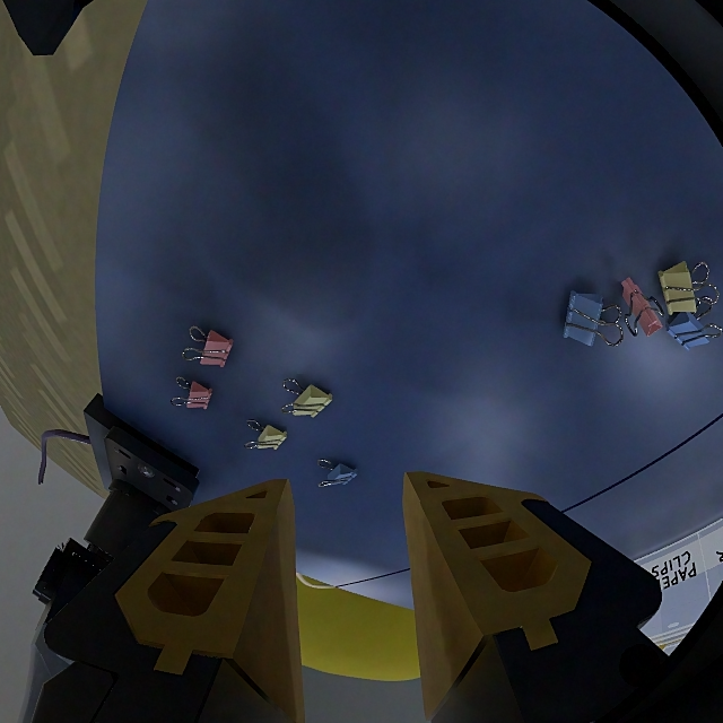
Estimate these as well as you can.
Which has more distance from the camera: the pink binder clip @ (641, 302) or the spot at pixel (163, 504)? spot at pixel (163, 504)
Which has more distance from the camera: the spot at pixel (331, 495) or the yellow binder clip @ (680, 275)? spot at pixel (331, 495)
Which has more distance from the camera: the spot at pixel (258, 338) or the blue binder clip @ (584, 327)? spot at pixel (258, 338)
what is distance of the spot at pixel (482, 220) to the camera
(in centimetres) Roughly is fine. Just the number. 9
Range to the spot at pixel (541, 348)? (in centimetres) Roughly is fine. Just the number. 11
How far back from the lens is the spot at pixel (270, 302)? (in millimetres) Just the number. 117
